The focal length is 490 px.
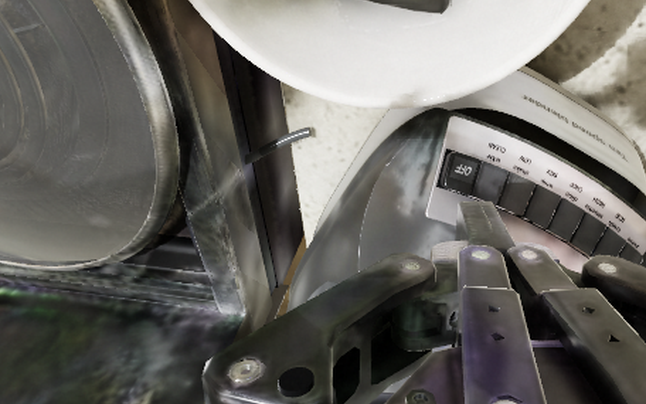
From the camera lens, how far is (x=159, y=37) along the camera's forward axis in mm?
218

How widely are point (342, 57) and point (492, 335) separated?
14.4 cm

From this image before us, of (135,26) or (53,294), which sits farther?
(53,294)

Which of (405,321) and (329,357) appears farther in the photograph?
(405,321)

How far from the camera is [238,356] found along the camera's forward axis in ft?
0.30

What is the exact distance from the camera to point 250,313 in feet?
1.12

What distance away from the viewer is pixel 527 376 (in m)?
0.08

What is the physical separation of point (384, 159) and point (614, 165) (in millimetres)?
105

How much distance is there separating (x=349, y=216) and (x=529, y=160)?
3.31 inches

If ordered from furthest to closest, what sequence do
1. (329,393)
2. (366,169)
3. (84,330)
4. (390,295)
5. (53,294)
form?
1. (53,294)
2. (84,330)
3. (366,169)
4. (390,295)
5. (329,393)

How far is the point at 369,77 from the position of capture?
19.5 cm

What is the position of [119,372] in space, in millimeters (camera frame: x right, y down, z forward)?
(-114, 97, 314)

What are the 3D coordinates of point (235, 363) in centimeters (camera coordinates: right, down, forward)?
(-1.4, 2.8, 9.2)

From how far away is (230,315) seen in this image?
0.34 m

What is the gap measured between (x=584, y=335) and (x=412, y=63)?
0.14 metres

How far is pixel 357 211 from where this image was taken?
0.22 meters

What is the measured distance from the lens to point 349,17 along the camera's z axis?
0.21 m

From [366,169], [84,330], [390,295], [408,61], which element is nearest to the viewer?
[390,295]

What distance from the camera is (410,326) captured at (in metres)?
0.12

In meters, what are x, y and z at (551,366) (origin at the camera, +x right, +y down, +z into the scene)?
(0.043, 0.031, 0.088)

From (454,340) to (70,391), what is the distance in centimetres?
26.2

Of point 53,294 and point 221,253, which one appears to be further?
point 53,294

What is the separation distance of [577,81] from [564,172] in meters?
0.06
